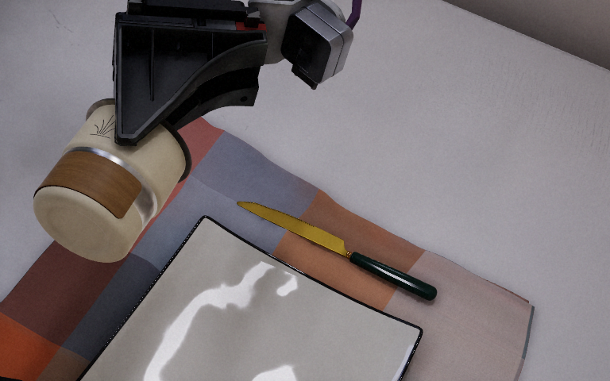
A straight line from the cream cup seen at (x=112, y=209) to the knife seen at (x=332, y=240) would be 0.321 m long.
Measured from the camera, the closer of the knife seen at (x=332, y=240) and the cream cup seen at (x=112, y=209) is the cream cup.
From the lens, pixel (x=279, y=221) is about 0.867 m away.
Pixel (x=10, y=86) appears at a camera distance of 0.918 m.
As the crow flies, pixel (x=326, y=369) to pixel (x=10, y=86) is 0.412 m.
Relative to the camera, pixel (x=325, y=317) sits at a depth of 0.805 m.
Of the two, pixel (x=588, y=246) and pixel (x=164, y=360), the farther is pixel (x=588, y=246).
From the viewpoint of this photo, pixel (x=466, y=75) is 1.031 m away.
